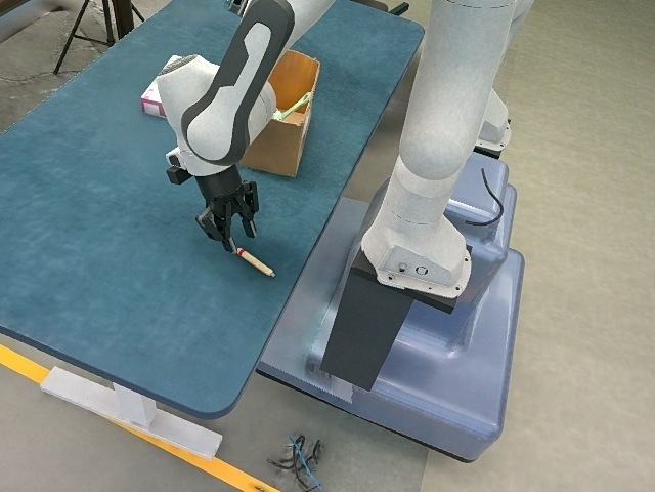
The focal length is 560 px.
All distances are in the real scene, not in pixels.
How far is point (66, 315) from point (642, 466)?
1730mm

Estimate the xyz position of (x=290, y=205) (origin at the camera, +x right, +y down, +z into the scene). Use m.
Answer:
(-0.079, -0.086, 1.181)

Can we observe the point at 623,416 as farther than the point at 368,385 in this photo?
Yes

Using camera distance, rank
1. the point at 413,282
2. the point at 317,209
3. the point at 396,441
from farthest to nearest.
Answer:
the point at 396,441
the point at 317,209
the point at 413,282

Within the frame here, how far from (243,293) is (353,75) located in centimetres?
79.0

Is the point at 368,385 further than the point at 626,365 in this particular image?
No

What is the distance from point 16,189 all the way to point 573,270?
197.6 centimetres

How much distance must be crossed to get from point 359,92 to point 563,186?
1.483m

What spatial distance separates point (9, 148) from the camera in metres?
1.161

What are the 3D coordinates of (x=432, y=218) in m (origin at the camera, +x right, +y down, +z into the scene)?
(0.185, -0.048, 0.983)

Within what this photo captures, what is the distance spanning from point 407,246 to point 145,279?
18.88 inches

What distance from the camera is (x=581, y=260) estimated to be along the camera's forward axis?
2.277m

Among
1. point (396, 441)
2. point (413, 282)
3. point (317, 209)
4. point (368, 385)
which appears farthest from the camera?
point (396, 441)

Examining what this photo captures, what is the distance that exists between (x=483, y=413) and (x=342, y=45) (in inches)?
42.96

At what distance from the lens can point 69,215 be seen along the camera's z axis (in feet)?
3.518

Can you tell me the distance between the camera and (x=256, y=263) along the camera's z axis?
105.5 centimetres

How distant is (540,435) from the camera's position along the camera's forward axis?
69.04 inches

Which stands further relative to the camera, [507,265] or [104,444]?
[507,265]

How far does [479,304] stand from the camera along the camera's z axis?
1.649 m

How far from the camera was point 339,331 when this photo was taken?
1278 mm

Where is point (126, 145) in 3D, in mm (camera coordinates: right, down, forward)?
(-441, -221, 1220)

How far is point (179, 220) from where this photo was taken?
1.107 m

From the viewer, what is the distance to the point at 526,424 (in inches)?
69.63
